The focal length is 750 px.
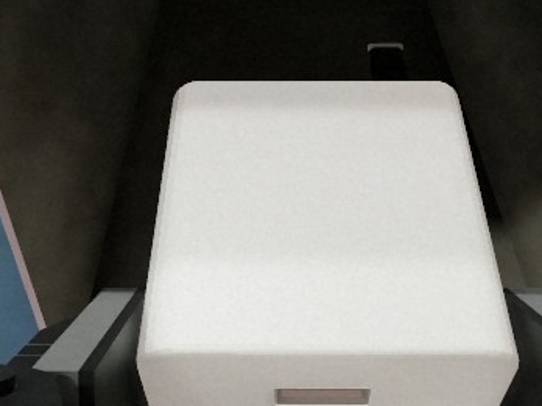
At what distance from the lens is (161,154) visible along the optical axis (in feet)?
0.685

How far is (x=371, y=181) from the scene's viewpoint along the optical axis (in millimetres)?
114

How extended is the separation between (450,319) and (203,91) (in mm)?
56

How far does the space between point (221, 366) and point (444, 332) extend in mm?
29

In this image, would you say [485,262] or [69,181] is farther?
[69,181]

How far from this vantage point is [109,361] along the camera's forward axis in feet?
0.277

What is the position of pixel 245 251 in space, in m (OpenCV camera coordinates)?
(-0.004, 0.007, 0.106)

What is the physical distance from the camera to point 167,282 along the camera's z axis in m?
0.103

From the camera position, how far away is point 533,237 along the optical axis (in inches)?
6.62

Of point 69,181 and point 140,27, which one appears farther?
point 140,27

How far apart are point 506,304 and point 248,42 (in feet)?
0.551

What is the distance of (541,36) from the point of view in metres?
0.160

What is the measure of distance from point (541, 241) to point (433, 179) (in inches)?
2.41

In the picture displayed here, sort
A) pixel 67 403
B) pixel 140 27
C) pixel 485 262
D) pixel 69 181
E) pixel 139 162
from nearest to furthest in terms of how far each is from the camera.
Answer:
1. pixel 67 403
2. pixel 485 262
3. pixel 69 181
4. pixel 139 162
5. pixel 140 27

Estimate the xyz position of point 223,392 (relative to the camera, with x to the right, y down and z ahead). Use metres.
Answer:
(-0.007, 0.026, 0.105)

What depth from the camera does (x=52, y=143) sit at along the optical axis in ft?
0.470

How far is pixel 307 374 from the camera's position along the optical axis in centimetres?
10.1
